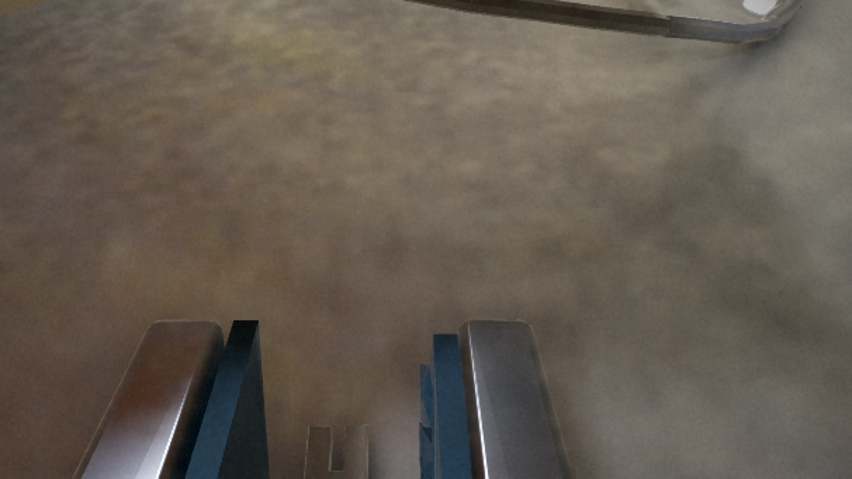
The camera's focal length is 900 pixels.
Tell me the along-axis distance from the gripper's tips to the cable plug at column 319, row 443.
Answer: 1.2cm.
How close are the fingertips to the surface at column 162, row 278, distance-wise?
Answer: 4.8cm.
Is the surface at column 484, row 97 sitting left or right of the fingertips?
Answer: Right.
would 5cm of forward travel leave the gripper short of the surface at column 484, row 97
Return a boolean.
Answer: True
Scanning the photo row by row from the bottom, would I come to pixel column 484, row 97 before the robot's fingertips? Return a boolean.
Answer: False.
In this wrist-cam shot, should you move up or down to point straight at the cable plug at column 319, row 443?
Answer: Down.
